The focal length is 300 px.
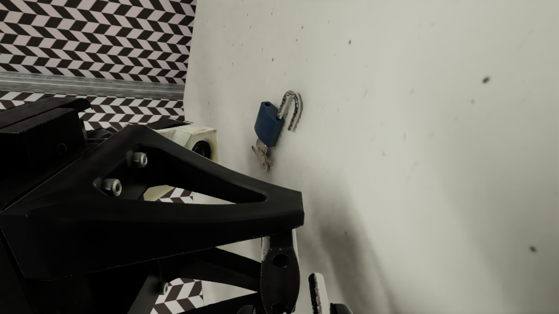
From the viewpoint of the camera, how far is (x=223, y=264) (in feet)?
0.433

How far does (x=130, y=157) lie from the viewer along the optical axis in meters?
0.108

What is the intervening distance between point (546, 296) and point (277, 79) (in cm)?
18.7

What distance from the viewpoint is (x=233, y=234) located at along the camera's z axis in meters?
0.093

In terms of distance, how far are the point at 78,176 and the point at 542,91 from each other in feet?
0.415

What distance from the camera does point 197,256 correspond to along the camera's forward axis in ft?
0.447

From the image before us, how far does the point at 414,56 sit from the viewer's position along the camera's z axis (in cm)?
11.2

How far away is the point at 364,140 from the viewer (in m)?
0.137

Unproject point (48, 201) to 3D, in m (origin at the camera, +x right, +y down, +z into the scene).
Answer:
(-0.058, 0.011, 0.076)

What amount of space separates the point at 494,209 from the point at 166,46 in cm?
72.3

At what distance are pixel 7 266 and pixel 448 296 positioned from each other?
0.420 feet

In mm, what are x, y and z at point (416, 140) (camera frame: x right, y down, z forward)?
(50, -6, 111)

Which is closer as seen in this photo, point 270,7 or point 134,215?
point 134,215

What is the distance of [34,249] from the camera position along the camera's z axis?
2.91 inches

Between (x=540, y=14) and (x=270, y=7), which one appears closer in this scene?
(x=540, y=14)

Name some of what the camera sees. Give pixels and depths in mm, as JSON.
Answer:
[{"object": "silver keys", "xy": [263, 158], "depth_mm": 240}, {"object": "blue padlock", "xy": [266, 119], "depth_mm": 215}]

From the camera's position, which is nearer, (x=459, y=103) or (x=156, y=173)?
(x=459, y=103)

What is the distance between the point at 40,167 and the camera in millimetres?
91
